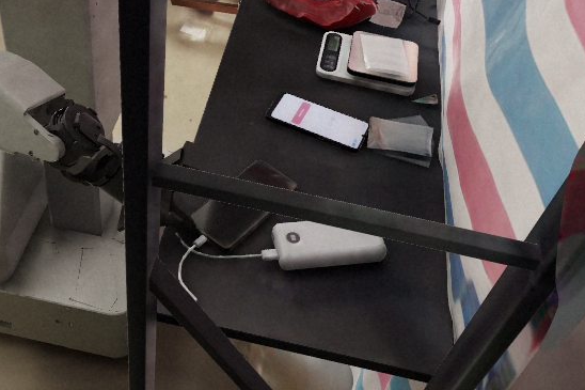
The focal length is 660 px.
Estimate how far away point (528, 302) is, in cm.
58.5
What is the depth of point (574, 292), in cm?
55.3
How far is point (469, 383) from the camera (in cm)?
69.6
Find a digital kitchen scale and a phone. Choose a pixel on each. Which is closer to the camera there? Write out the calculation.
Digital kitchen scale: at (344, 50), depth ~ 123.2 cm
Phone: at (336, 129), depth ~ 108.8 cm
Comparison: 108.8 < 123.2
Closer to the camera: phone
